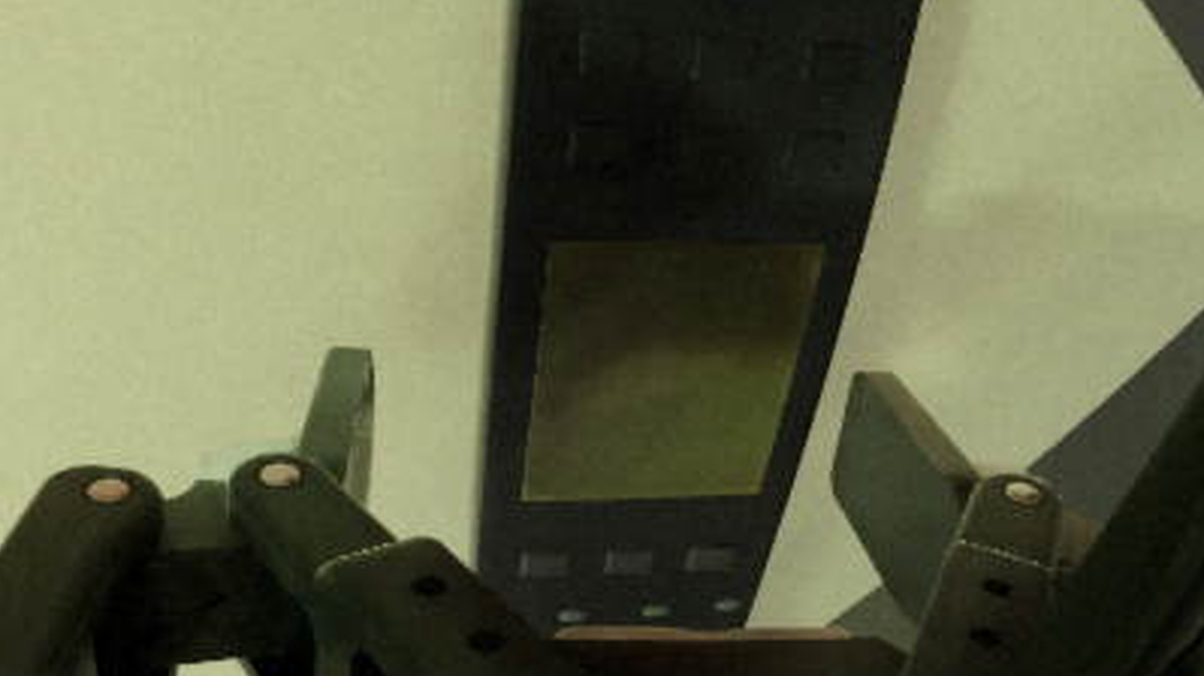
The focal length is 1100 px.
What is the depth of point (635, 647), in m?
0.10
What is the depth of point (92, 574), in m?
0.10
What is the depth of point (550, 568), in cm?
17.4
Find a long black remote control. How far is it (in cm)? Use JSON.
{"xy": [659, 49], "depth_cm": 12.9}
